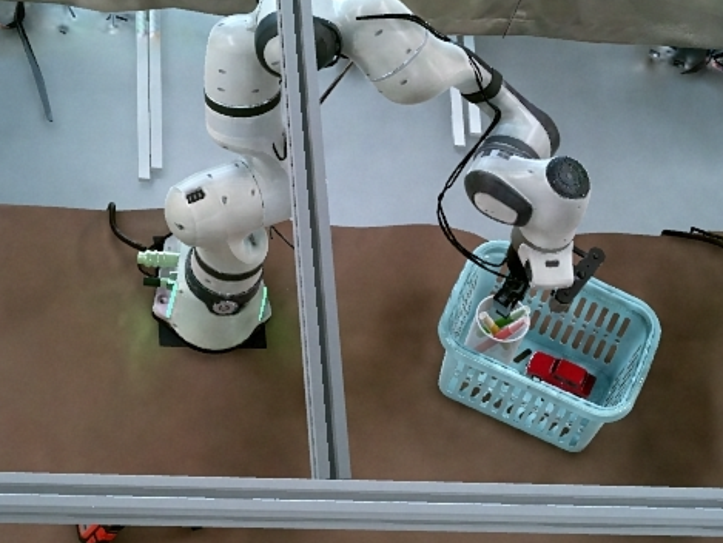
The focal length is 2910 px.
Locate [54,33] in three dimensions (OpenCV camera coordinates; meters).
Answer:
(-0.608, -0.472, 5.766)

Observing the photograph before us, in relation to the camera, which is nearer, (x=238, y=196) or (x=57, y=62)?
(x=238, y=196)

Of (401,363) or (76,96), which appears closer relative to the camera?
(401,363)

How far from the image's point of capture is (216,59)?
4148 mm

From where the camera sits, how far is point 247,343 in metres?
4.600

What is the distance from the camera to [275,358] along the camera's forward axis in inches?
181.00

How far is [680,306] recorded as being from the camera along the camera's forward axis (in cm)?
480.3

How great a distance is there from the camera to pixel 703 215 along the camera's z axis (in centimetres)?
583.4

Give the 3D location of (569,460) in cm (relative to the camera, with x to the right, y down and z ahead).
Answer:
(32.9, 29.9, 460.1)

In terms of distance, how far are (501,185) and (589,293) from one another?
43.3 cm

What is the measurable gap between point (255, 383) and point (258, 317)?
106 millimetres

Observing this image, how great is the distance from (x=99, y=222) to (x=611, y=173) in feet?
4.916

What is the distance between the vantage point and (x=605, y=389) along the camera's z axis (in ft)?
15.357

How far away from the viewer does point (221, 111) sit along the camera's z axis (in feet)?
13.736

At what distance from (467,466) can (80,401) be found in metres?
0.613

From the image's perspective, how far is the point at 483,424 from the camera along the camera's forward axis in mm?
4606

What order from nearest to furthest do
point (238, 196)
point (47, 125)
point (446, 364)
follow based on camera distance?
point (238, 196) < point (446, 364) < point (47, 125)

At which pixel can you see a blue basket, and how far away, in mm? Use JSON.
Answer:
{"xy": [524, 387], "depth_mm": 4454}
